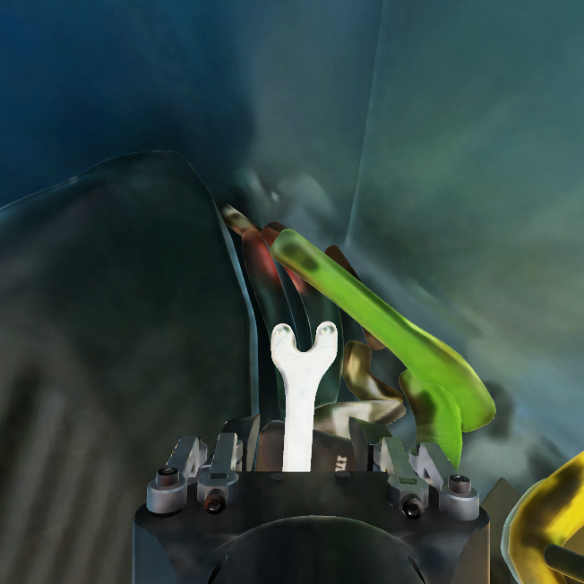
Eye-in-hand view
<question>Of pixel (256, 38) and the steel pin spanner at pixel (313, 366), which lies nearer to the camera? Use a full sentence.</question>
<answer>In this photo, of pixel (256, 38) and the steel pin spanner at pixel (313, 366), the one closer to the camera is pixel (256, 38).</answer>
<question>Given pixel (548, 30) and pixel (398, 177), return the one closer to the camera. Use a full sentence.</question>
<answer>Between pixel (398, 177) and pixel (548, 30), the nearer to the camera turns out to be pixel (548, 30).</answer>
<question>Camera distance of pixel (414, 373)? Use a full sentence.</question>
<answer>In this image, the depth of pixel (414, 373) is roughly 306 mm.</answer>
<question>In terms of distance from the camera, by what margin does pixel (230, 160) exceed pixel (495, 355)? Use a full sentence.</question>
<answer>The distance from the camera to pixel (230, 160) exceeds that to pixel (495, 355) by 57 mm.</answer>
